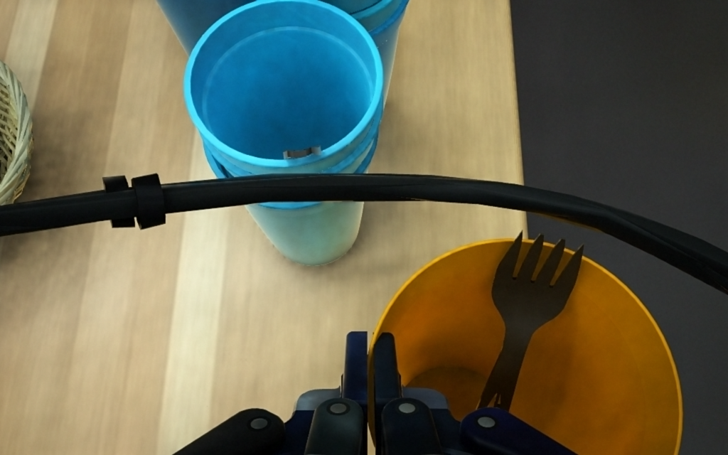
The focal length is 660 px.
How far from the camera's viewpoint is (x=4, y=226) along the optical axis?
0.319 ft

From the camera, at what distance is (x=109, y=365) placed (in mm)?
366

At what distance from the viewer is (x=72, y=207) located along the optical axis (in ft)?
0.331

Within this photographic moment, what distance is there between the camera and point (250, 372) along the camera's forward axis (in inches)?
14.33

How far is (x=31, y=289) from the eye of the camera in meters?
0.382

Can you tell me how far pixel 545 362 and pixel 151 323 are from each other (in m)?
0.219

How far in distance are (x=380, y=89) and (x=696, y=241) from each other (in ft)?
0.486

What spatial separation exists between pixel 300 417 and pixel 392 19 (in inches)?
7.92

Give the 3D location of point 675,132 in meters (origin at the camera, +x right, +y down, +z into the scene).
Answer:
(0.702, -0.214, 1.497)

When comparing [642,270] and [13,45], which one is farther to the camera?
[642,270]

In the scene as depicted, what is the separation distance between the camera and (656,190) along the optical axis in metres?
1.448

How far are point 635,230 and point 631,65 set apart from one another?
159.0 cm

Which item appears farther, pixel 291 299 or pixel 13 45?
pixel 13 45

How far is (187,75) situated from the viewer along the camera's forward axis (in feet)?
0.830

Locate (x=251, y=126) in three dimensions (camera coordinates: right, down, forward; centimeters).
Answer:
(-5.4, -4.9, 32.1)

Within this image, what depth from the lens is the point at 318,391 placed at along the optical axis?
0.177m

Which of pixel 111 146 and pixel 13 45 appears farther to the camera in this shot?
pixel 13 45
